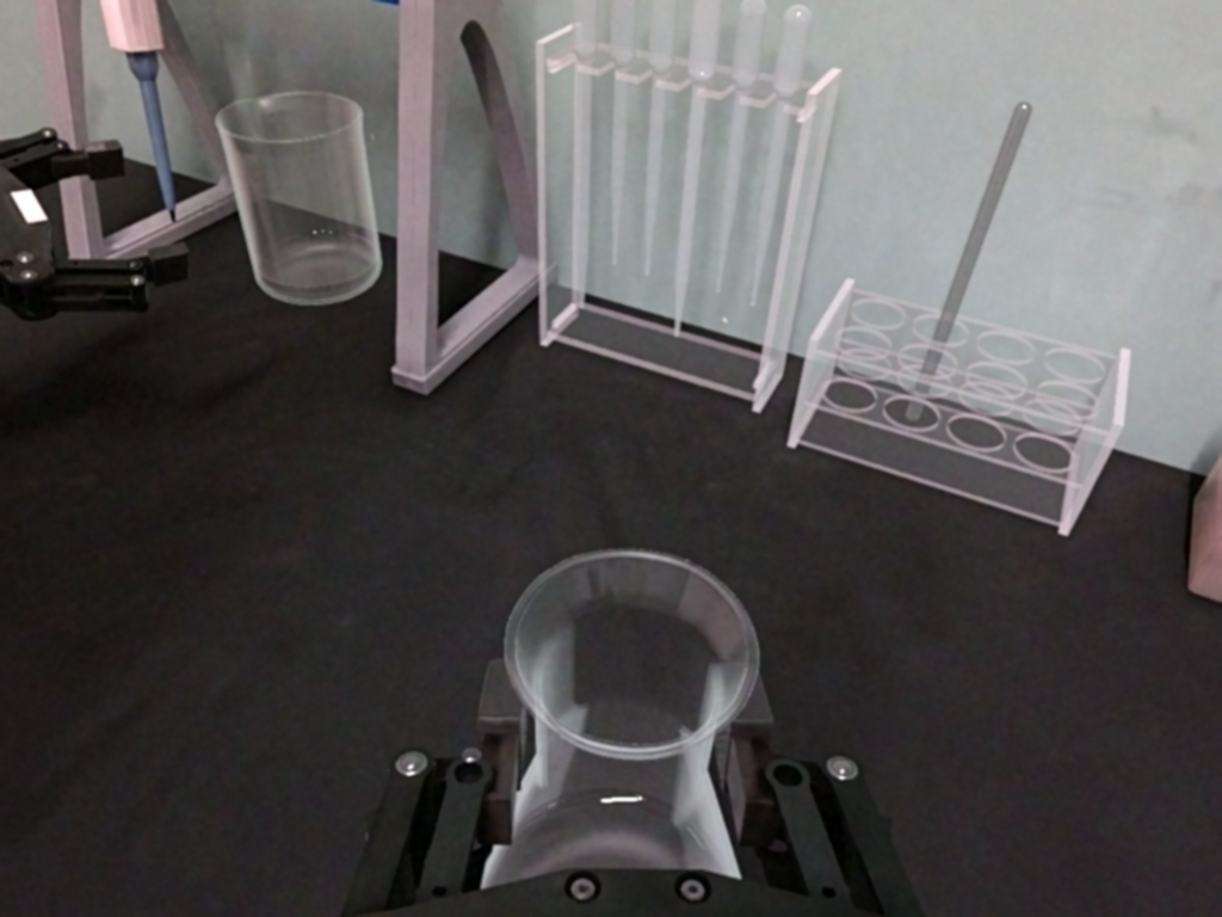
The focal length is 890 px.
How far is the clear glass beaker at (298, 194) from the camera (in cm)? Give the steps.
Actual size ~ 14.5 cm
Opposite edges: (285, 92), (313, 304)
Size in the image = sqrt((313 - 285)**2 + (304 - 92)**2) = 214 px
Distance = focal length * actual size / size in the image = 890 * 14.5 / 214 = 60.3 cm
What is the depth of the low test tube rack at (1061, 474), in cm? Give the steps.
Actual size ~ 15.6 cm
Opposite edges: (803, 367), (1113, 446)
Size in the image = sqrt((1113 - 803)**2 + (446 - 367)**2) = 320 px
Distance = focal length * actual size / size in the image = 890 * 15.6 / 320 = 43.4 cm
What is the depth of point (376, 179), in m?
0.689
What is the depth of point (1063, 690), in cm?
40.0
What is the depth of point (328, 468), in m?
0.495
